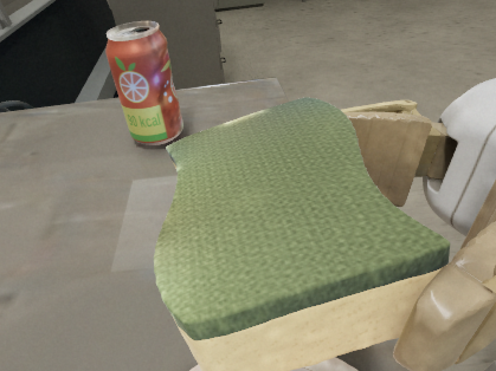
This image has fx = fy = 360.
**Estimate the camera's range to the sponge @ (300, 286). (Unit: centimeters)**
9.0 cm.

**Please tell me the depth of the soda can @ (146, 52) as seen from the camera. (Unit: centimeters)**
35.6 cm.

**How wide is the soda can @ (146, 52), so I know how far to open the claw? (Unit: centimeters)**
6.1 cm.

